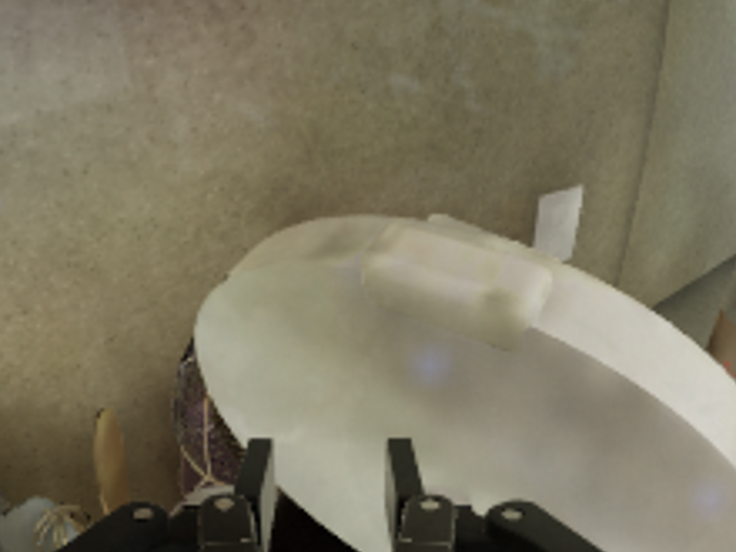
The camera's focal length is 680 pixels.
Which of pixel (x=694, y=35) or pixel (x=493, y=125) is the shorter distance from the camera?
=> Pixel (x=493, y=125)
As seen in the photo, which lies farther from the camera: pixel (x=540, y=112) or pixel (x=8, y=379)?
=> Pixel (x=540, y=112)
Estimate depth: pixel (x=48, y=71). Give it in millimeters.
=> 342 mm
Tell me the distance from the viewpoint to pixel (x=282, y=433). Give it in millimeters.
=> 297 mm
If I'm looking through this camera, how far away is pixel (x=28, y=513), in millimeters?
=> 390 mm
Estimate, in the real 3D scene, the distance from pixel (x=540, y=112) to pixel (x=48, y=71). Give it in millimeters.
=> 425 mm
